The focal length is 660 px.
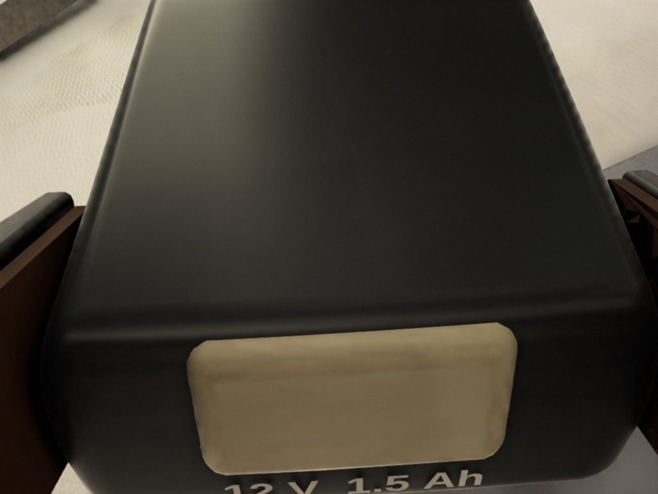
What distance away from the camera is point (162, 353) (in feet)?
0.201

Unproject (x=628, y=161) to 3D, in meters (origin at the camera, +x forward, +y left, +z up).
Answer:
(0.168, -0.076, 0.022)

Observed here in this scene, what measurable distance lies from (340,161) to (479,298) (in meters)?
0.024

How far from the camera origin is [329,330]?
61 mm

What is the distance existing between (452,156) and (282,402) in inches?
1.35

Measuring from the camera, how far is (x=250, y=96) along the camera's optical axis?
86 mm

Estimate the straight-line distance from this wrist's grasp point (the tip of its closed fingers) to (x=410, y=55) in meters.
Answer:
0.032

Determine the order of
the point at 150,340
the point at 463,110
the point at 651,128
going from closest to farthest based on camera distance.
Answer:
1. the point at 150,340
2. the point at 463,110
3. the point at 651,128

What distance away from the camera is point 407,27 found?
3.80 inches

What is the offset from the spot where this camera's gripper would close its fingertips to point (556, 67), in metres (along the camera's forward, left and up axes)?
(0.000, -0.028, 0.029)

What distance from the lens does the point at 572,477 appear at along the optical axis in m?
0.075

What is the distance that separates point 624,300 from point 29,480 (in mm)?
60

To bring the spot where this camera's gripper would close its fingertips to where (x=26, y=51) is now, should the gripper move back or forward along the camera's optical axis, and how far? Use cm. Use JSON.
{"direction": "forward", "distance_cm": 19.0}

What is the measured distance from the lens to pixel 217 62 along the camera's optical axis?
92mm

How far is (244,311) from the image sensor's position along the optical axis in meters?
0.062

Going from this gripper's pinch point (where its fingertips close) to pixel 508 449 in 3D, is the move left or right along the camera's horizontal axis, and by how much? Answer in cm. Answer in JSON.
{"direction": "right", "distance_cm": 1.7}

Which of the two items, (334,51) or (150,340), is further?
(334,51)

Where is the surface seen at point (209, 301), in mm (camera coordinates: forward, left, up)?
(63, 11, -5)

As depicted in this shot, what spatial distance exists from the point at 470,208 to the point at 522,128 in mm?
16

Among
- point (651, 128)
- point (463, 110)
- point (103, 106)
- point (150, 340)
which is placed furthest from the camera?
point (103, 106)

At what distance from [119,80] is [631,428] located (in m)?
0.228

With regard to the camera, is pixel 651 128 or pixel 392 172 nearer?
pixel 392 172

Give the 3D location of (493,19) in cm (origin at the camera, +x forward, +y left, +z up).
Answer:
(9.8, -2.4, 3.3)

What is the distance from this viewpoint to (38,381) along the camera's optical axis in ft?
0.224

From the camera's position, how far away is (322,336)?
6.1 cm
